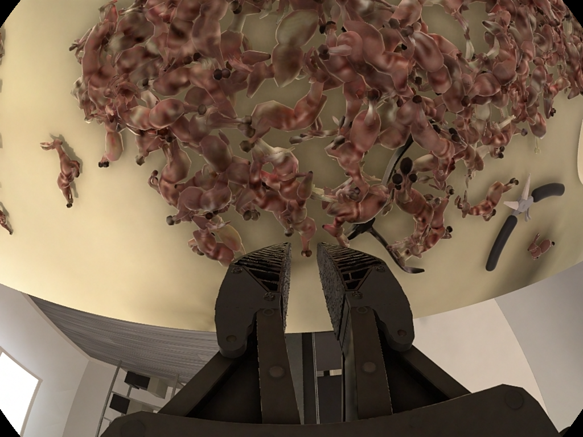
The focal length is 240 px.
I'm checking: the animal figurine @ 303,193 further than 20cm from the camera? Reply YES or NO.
NO

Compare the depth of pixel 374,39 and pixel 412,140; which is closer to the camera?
pixel 374,39

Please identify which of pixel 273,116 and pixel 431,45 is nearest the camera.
pixel 431,45

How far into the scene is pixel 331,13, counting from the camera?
7.5cm

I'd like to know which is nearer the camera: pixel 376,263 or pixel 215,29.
pixel 215,29

